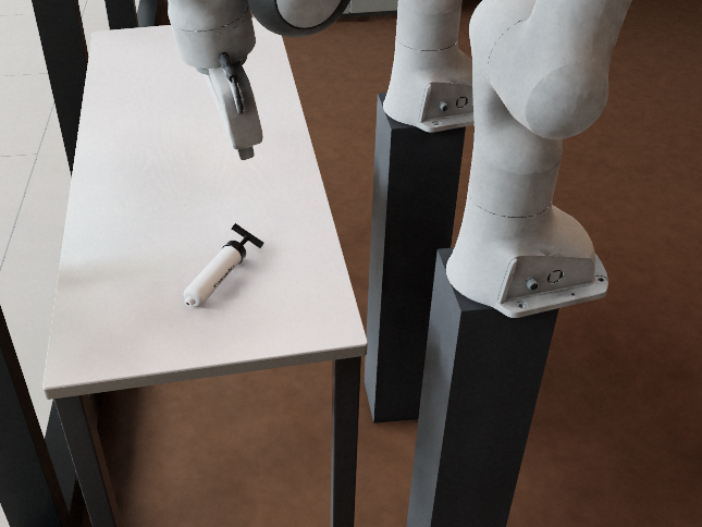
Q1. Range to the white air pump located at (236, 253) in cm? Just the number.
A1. 131

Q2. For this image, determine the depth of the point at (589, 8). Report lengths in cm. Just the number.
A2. 92

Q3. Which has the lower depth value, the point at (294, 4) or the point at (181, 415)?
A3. point at (294, 4)

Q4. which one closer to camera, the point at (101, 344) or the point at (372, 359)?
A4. point at (101, 344)

